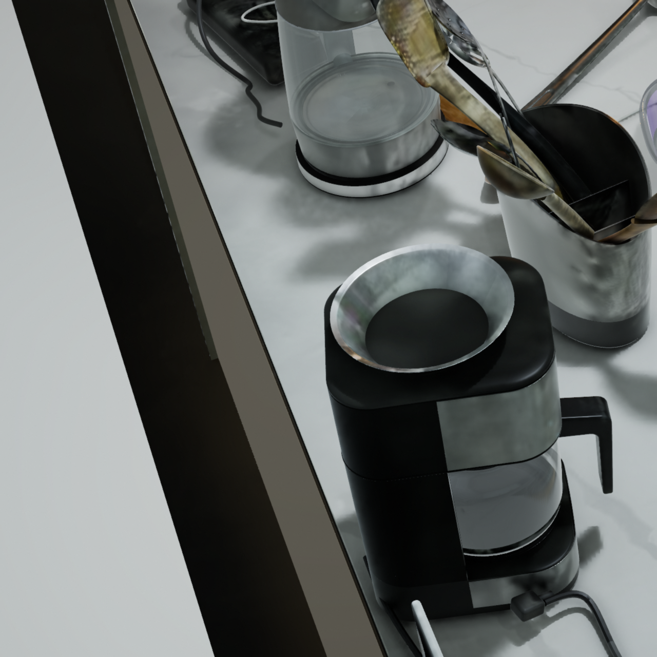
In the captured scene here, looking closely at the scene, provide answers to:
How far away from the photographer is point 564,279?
1.757 meters

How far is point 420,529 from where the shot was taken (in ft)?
5.041

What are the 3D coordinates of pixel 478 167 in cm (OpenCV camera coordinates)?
(14.9, -16.0, 201.5)

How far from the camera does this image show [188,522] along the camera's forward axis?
2.984m

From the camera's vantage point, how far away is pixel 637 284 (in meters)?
1.745

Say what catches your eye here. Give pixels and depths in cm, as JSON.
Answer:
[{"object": "wooden spatula", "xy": [414, 37], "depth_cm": 173.7}]

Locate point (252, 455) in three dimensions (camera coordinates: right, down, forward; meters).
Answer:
(-0.115, 0.192, 3.060)

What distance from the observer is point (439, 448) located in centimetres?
147.6

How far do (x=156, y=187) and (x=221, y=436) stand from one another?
0.646 m

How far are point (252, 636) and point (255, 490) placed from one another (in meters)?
0.273

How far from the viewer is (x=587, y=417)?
5.076 feet

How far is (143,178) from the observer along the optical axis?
11.817 feet

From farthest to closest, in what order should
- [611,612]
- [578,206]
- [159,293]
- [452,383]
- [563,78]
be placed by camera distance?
[159,293], [563,78], [578,206], [611,612], [452,383]

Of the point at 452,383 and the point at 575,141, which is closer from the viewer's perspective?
the point at 452,383

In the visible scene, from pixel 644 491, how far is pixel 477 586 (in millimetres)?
183

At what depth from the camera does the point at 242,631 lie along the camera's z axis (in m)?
2.817

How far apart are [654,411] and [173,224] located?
1.414m

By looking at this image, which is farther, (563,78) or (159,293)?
(159,293)
